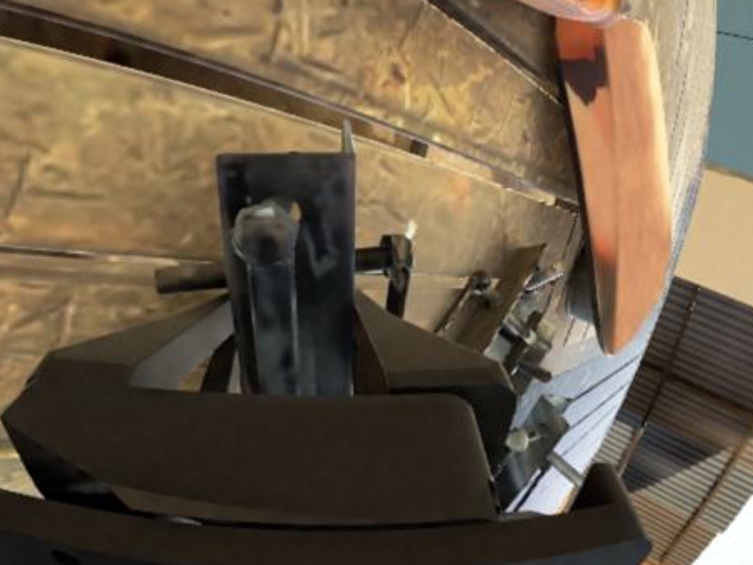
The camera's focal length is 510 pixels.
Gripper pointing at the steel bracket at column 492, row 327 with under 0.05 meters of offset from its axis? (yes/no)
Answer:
No
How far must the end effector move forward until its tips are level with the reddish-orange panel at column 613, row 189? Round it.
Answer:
About 0.15 meters
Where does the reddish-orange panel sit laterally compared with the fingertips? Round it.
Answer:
0.19 meters to the right
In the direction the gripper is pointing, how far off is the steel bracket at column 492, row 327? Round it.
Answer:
About 0.09 meters
